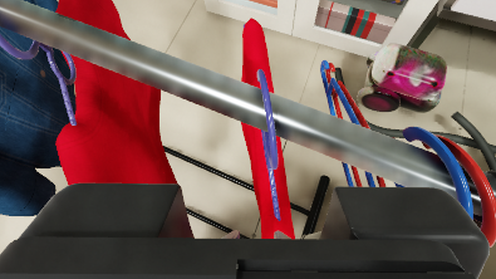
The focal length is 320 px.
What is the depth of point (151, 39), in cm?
135.3
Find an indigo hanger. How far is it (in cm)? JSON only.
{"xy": [273, 153], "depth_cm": 17.6}
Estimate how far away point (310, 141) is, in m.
0.177
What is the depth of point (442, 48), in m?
1.326
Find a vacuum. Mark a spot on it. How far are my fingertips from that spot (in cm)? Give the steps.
Where the fingertips would meet: at (256, 238), depth ≈ 15.3 cm
Vacuum: at (391, 65), depth ≈ 102.3 cm
Forward = object depth − fingertip depth = 102.3 − 15.3 = 87.0 cm
Right of the fingertips ≈ 41.6 cm
Down from the fingertips ≈ -15.8 cm
Straight-line distance = √(forward² + right² + down²) = √(87.0² + 41.6² + (-15.8)²) = 97.7 cm
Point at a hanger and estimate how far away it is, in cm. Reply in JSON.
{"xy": [453, 170], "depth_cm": 15.6}
